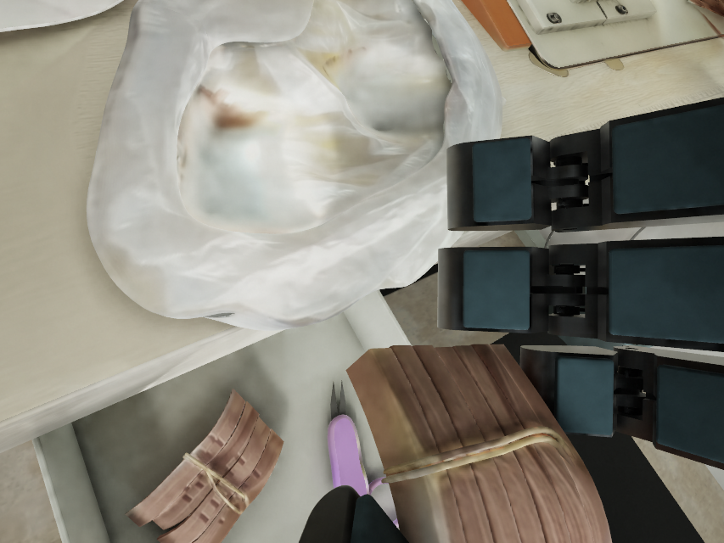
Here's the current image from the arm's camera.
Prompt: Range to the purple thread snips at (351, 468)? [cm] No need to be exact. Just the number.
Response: 28

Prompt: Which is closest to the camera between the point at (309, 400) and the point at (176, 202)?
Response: point at (176, 202)

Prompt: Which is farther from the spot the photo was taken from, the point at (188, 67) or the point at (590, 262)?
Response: point at (188, 67)

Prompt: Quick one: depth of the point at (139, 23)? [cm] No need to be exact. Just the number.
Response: 20

